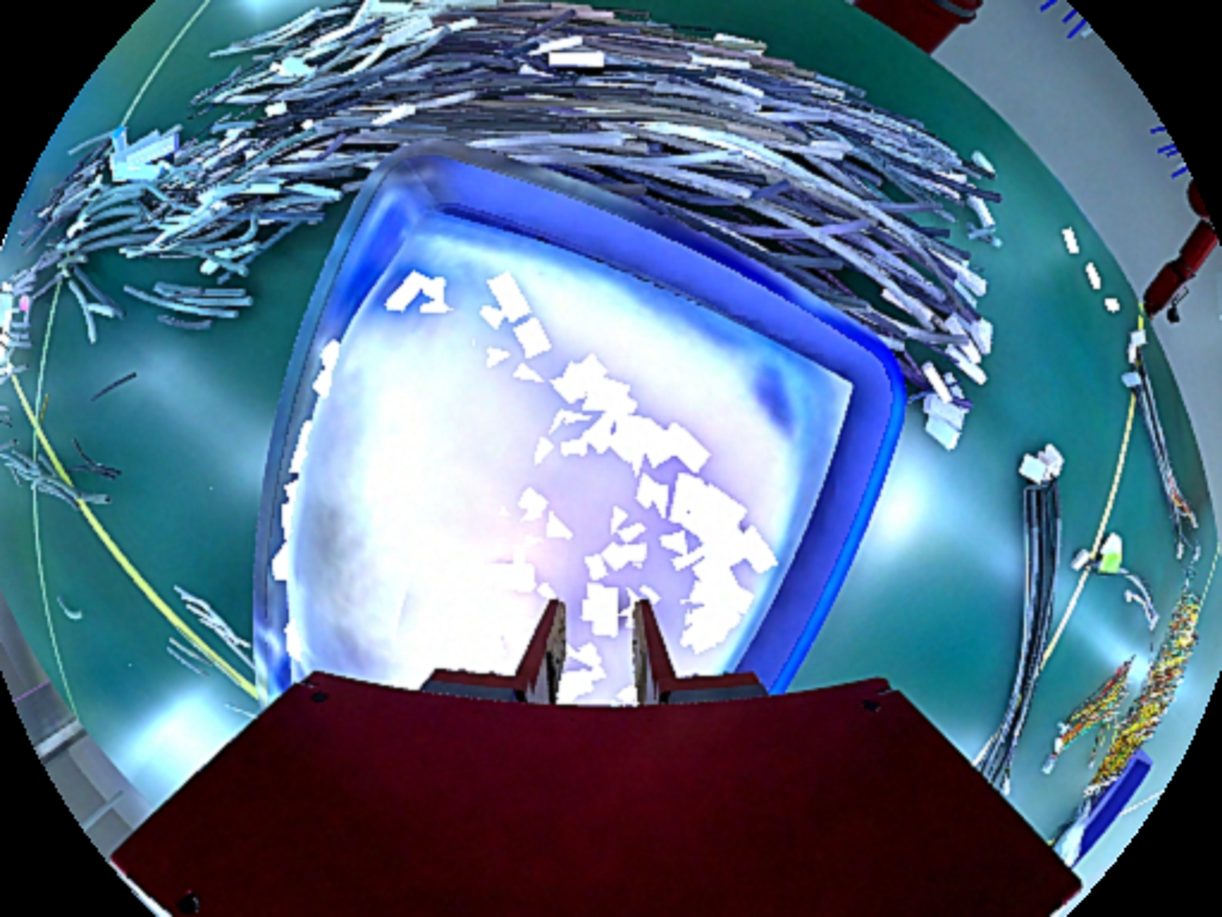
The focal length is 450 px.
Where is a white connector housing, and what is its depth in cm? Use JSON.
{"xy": [497, 571], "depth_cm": 17.3}
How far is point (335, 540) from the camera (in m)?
0.160
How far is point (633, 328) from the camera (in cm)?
18.2
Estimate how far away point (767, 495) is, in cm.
18.4
